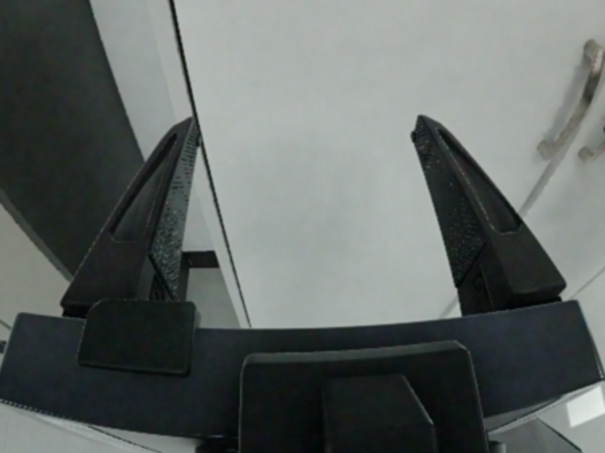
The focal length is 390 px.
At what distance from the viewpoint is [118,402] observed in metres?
0.048

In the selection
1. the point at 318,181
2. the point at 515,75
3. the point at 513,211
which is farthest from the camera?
the point at 318,181

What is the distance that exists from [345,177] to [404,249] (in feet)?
0.439

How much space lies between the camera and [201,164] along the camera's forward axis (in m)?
0.267

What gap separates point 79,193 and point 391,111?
0.396 m

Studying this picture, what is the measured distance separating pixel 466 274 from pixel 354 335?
0.146 ft

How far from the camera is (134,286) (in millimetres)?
68

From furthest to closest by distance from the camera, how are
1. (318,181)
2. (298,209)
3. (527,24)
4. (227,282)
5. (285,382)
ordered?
1. (227,282)
2. (298,209)
3. (318,181)
4. (527,24)
5. (285,382)

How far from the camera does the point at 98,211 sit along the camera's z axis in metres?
0.488

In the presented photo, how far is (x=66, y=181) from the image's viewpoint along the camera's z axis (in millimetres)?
400

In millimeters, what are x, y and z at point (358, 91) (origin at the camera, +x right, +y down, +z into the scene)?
(35, -82, 224)

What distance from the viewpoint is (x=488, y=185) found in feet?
0.303

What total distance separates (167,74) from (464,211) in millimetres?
186

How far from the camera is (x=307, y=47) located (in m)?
0.197

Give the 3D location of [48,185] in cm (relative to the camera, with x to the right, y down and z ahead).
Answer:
(-28.1, -4.1, 36.2)

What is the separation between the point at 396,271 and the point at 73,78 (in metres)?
0.457

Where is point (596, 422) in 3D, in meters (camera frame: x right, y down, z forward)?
(0.796, 0.544, 0.739)

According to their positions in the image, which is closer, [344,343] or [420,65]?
[344,343]

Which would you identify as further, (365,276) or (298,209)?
(365,276)

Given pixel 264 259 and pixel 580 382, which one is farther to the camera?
pixel 264 259

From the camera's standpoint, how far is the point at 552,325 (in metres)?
0.057

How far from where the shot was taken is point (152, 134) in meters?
0.632

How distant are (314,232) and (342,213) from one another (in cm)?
3.5
